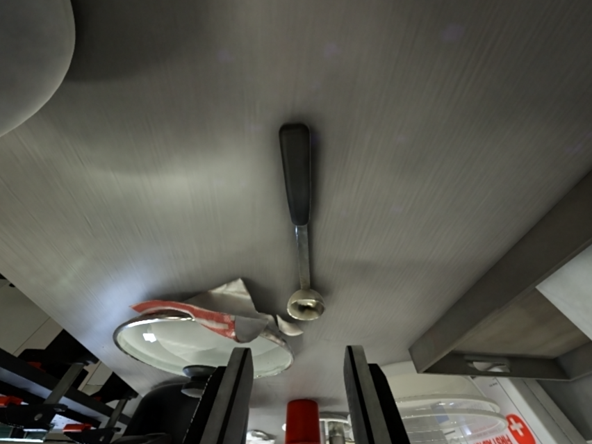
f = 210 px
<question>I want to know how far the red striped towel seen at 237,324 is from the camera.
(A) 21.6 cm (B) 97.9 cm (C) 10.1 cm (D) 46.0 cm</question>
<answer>(A) 21.6 cm</answer>
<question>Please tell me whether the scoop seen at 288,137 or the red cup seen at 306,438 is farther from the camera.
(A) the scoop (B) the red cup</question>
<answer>(B) the red cup</answer>
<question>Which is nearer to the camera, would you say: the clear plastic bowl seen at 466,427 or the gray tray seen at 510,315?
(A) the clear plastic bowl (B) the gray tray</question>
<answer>(B) the gray tray</answer>
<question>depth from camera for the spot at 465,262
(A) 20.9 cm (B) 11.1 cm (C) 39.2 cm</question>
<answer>(A) 20.9 cm</answer>
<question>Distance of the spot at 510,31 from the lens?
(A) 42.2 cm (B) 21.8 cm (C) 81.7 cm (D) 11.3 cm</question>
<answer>(D) 11.3 cm</answer>
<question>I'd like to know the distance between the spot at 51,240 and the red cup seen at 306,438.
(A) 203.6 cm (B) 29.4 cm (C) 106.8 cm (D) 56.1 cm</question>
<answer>(D) 56.1 cm</answer>
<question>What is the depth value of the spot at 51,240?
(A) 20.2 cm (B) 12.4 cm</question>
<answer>(A) 20.2 cm</answer>
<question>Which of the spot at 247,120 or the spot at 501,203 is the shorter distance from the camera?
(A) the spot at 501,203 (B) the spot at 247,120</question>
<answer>(B) the spot at 247,120</answer>
